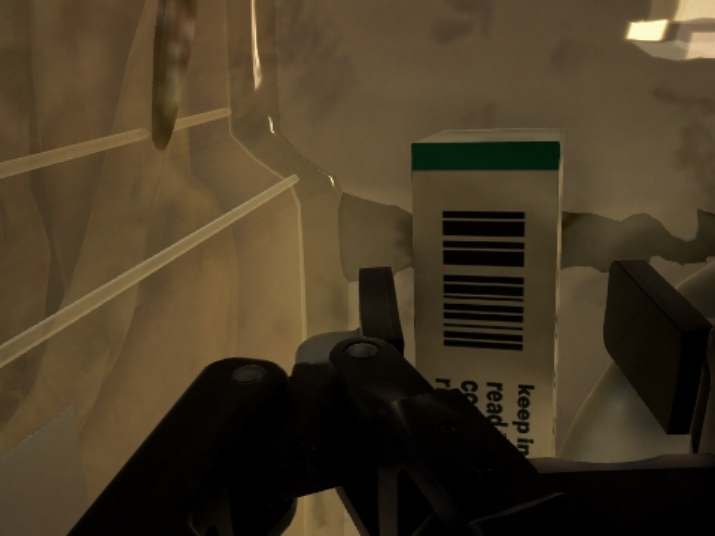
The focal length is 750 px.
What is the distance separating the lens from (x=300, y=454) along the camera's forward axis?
11.7cm

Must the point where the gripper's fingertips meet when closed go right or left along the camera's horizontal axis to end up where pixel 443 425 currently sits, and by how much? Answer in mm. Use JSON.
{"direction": "left", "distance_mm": 20}

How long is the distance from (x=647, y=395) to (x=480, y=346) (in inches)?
1.49

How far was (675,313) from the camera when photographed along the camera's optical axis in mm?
137

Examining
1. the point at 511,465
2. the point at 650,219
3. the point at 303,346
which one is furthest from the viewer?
the point at 650,219

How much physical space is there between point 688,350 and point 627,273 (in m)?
0.027

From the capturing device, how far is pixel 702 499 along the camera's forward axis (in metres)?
0.090

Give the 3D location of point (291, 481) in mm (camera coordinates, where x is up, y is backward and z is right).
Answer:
(-33, -117, -10)

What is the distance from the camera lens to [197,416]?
0.347 feet

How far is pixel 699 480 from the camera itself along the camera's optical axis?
94 mm

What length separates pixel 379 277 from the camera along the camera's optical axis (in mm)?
156

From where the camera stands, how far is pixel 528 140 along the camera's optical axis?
159 mm

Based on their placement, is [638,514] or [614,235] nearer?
[638,514]

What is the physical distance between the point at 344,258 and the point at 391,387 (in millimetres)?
106

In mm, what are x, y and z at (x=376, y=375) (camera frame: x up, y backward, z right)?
(-16, -114, 3)

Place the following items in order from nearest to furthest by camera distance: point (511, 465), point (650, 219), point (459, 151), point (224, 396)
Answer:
point (511, 465) < point (224, 396) < point (459, 151) < point (650, 219)

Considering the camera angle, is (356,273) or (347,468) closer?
(347,468)

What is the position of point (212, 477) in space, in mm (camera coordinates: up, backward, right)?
(-27, -95, -18)

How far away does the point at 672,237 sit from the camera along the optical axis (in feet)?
0.657

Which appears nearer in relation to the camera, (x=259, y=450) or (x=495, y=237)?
(x=259, y=450)

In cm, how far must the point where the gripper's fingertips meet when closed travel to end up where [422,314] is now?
1.7

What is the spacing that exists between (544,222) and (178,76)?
0.276ft

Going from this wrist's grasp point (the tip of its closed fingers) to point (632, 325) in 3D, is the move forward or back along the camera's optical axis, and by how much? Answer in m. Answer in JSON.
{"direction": "back", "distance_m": 0.018}

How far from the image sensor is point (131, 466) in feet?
0.313

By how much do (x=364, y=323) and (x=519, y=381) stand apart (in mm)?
51

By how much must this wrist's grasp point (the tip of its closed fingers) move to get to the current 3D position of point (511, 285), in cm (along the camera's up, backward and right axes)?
(0.4, 0.6, 0.3)

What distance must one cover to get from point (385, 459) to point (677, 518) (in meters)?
0.037
